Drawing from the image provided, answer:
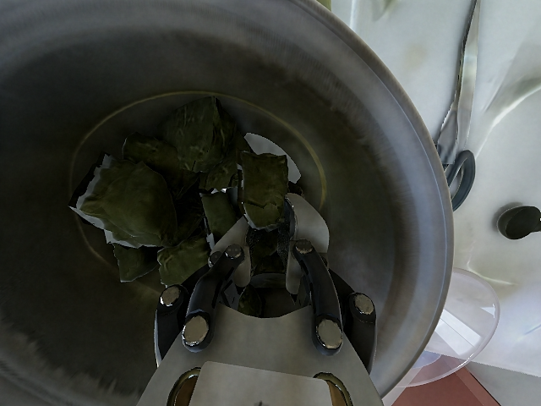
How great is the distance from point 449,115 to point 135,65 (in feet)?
0.840

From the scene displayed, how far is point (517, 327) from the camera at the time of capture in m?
0.271

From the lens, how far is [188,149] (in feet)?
0.436

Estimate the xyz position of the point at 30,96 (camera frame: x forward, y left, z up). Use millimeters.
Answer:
(72, 99, 44)

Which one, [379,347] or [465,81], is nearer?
[379,347]

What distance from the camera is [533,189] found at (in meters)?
0.204

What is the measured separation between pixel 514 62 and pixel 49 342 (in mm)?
434

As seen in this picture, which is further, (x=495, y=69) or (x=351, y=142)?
(x=495, y=69)

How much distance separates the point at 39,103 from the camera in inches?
3.03

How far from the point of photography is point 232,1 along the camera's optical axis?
49 mm

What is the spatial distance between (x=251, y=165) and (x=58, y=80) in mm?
88

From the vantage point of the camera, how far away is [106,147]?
130 mm

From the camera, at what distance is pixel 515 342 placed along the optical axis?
0.281 meters

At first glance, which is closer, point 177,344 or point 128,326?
point 177,344

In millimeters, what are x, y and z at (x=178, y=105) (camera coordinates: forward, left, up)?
(133, 70, 75)

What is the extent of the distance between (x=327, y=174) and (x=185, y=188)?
0.398ft

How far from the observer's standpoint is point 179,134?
13.8 centimetres
